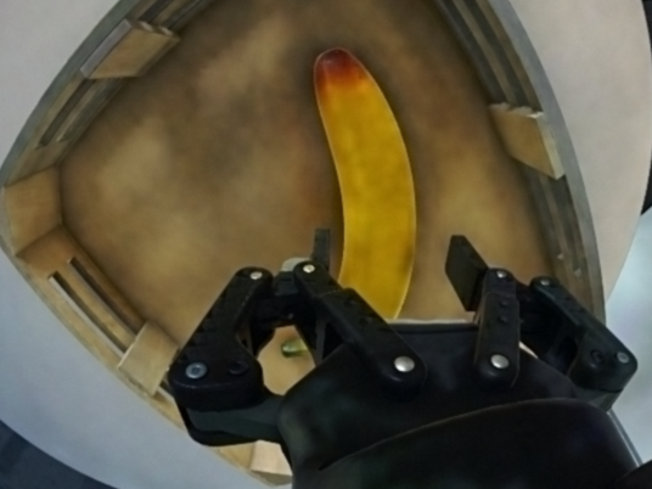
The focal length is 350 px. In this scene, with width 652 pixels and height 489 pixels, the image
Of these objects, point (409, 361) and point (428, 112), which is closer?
point (409, 361)

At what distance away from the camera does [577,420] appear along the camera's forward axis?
0.04 metres

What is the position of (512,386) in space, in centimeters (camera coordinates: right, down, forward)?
(4.9, 3.7, 7.7)

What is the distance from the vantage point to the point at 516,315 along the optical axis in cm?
9.4

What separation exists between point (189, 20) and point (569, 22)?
211 millimetres

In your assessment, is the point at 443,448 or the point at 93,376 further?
the point at 93,376

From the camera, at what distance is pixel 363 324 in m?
0.09

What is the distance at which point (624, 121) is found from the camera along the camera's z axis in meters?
0.16

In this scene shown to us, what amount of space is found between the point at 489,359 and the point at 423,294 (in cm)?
13.3

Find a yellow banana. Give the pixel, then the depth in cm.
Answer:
[376,279], 16.1 cm

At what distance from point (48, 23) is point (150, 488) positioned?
579 mm

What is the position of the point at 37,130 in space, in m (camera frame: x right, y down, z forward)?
(-0.136, -0.053, 0.117)

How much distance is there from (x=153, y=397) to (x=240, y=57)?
211mm

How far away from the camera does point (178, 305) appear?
0.22 metres

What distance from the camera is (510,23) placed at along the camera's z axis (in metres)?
0.10

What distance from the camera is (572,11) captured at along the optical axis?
13.2cm

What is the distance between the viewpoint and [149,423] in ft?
0.97

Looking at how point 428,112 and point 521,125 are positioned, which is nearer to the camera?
point 521,125
